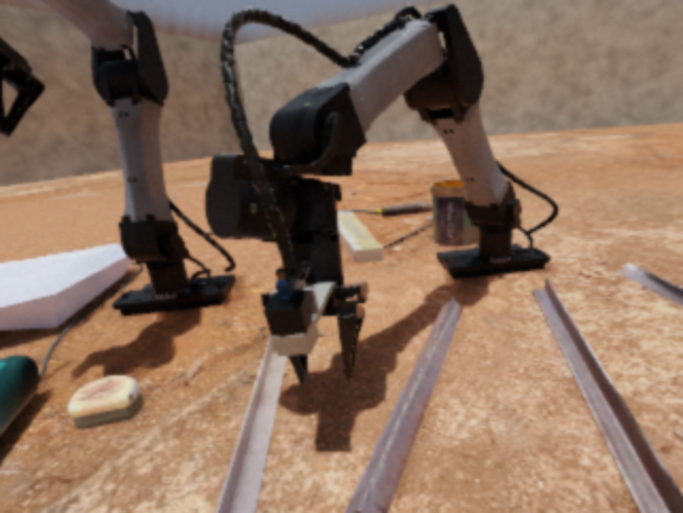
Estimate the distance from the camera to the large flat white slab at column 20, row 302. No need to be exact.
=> 27 inches
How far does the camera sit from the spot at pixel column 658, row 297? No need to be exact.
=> 24 inches
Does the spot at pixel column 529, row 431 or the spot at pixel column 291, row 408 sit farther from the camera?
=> The spot at pixel column 291, row 408
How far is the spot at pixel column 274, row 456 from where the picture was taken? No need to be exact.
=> 15 inches
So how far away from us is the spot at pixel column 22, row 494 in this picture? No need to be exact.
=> 15 inches
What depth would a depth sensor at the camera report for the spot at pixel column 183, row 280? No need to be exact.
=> 30 inches
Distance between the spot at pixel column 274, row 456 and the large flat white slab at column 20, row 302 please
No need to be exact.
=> 22 inches
